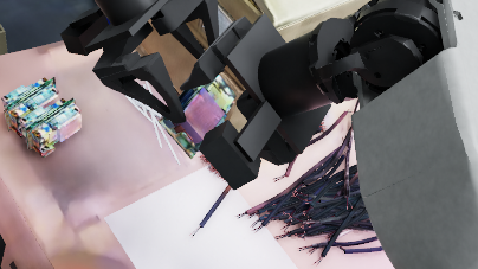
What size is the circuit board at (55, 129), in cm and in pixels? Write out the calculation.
Actual span ≈ 8.9 cm
Opposite edges: (29, 147), (80, 114)
Span in pixels = √((80 - 29)² + (147 - 114)²) = 61 px
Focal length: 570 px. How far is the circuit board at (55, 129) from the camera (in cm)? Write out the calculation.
Distance from the camera = focal length × actual span / span in pixels = 570 × 8.9 / 61 = 83.2 cm
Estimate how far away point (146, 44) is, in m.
1.002
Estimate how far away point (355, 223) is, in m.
0.871
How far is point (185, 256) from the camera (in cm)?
80.2
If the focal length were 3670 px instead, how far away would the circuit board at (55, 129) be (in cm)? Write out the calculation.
Distance from the camera = focal length × actual span / span in pixels = 3670 × 8.9 / 61 = 535.5 cm
